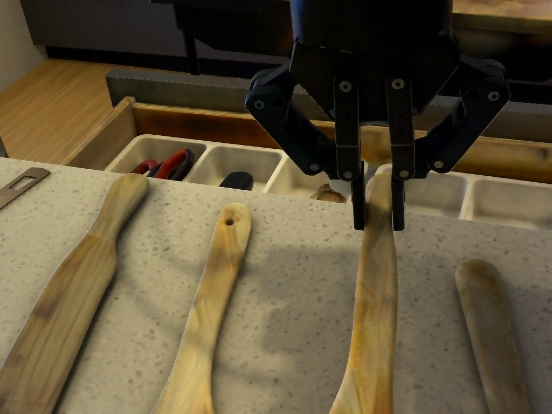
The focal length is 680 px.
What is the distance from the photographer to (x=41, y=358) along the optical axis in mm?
386

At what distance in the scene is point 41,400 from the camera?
363 mm

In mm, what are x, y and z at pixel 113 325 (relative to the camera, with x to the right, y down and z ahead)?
(-99, 72, 416)

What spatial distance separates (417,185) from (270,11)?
585mm

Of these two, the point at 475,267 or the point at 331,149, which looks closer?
the point at 331,149

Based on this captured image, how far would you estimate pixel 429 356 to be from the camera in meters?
0.379

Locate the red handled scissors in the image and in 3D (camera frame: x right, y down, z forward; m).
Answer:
(152,166), at (-0.141, -0.046, 0.778)

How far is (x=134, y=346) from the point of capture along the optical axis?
0.402 m

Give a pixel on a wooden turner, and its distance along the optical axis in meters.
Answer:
[380,318], 0.339 meters

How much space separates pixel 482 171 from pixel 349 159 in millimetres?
381

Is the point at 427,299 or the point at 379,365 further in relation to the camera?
the point at 427,299

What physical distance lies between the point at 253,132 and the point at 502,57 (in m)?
0.320

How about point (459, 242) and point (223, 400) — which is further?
point (459, 242)

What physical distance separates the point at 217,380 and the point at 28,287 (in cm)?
15.6

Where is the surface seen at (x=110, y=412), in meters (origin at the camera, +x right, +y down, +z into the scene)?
(-0.088, 0.110, 0.365)

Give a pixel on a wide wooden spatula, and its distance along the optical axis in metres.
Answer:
(28, 381), 0.374 metres

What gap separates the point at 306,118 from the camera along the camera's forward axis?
38.2 centimetres

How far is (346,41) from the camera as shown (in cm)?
30.0

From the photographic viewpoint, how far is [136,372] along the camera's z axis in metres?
0.386

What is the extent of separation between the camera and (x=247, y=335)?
1.317 feet
